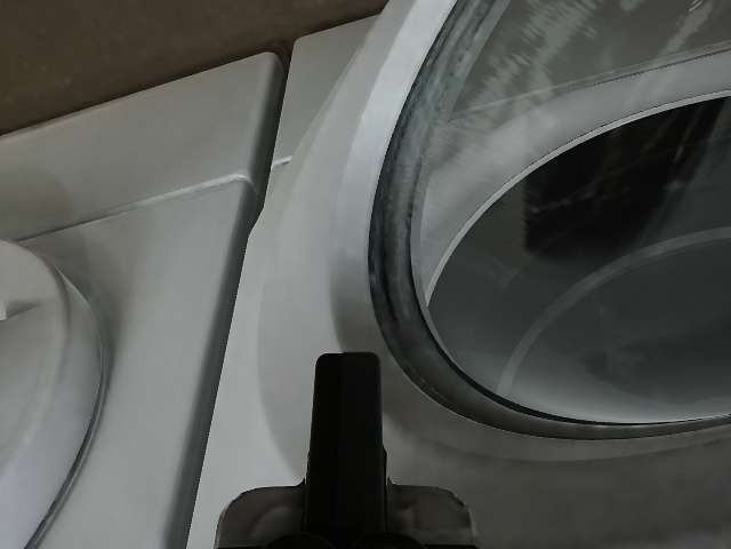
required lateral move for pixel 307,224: Left
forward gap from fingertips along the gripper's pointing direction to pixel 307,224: 260 mm
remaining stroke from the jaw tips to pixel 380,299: 186 mm
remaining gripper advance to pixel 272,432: 118 mm
